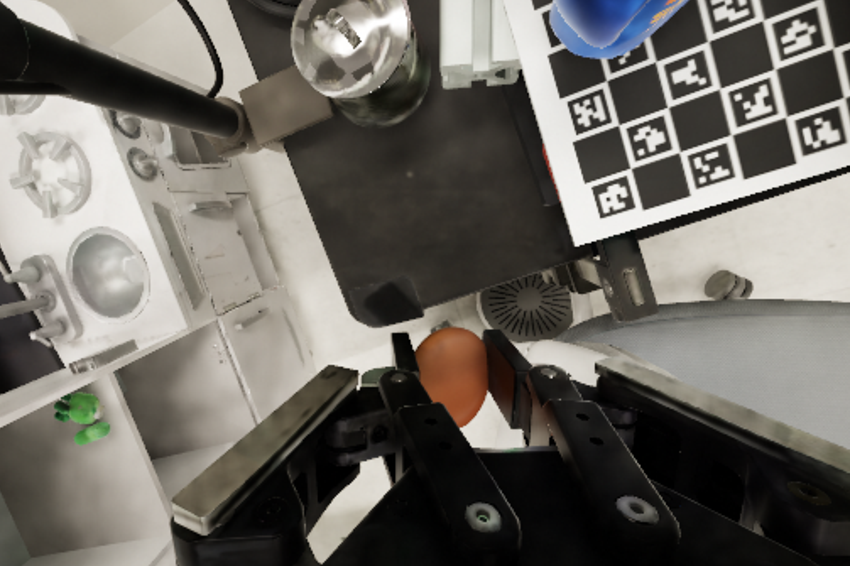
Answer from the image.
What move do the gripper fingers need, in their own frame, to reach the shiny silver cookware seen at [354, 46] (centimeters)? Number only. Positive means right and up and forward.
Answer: [-3.8, 12.7, 4.7]
